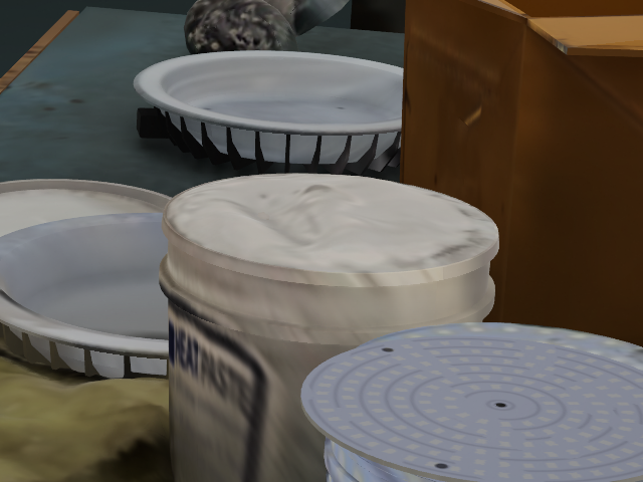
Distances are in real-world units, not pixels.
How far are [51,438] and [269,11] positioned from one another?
0.61 metres

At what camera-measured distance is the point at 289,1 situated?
1.38 metres

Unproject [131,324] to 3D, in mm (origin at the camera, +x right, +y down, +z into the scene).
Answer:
(-74, 33, 928)

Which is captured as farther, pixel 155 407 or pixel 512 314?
pixel 512 314

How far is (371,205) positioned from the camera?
2.569ft

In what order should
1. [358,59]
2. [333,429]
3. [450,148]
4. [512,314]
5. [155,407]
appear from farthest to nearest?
1. [358,59]
2. [450,148]
3. [512,314]
4. [155,407]
5. [333,429]

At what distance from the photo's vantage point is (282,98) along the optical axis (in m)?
1.28

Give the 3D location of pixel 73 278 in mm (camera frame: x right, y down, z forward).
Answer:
(-100, 15, 967)

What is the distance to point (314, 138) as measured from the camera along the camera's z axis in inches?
45.62

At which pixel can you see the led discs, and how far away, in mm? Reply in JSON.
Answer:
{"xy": [340, 477], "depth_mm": 658}

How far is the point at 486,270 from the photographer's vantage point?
76.9 cm

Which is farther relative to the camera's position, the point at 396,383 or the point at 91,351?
the point at 91,351

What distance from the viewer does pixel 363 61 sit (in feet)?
4.23

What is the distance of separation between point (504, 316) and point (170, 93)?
369 millimetres

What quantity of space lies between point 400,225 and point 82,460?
131 millimetres

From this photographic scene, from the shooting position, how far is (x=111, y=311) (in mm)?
941

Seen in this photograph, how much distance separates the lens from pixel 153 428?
79.6cm

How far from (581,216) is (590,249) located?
0.01 meters
